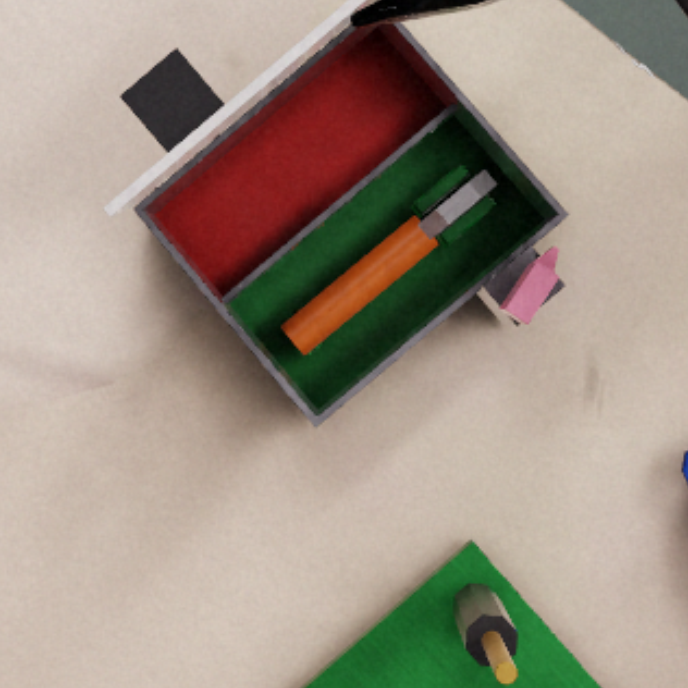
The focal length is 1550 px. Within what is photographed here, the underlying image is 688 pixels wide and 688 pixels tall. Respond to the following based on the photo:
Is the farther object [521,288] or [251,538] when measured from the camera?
[251,538]

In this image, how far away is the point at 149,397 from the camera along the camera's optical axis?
25.26 inches

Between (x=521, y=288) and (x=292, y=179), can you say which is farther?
(x=292, y=179)

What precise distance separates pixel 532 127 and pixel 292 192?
0.10 m

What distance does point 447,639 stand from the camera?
24.98 inches

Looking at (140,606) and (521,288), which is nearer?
(521,288)

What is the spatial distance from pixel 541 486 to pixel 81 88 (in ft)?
0.82

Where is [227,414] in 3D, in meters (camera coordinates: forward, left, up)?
(0.642, 0.048, -0.029)

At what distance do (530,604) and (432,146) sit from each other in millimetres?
189

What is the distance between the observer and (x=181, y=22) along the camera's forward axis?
25.08 inches

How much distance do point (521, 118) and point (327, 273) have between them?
0.335 ft

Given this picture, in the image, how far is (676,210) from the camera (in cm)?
64.0

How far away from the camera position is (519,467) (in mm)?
643

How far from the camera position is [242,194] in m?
0.63

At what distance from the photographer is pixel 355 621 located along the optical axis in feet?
2.12

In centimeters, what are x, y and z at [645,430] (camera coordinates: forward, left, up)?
(64.3, -12.1, -3.4)

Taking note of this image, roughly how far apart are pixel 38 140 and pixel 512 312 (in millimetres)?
215

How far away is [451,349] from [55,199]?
17.6 centimetres

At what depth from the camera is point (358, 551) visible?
0.64 metres

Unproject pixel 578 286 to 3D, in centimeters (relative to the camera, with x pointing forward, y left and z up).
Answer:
(64.1, -9.5, 2.4)

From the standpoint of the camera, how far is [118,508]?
643 millimetres
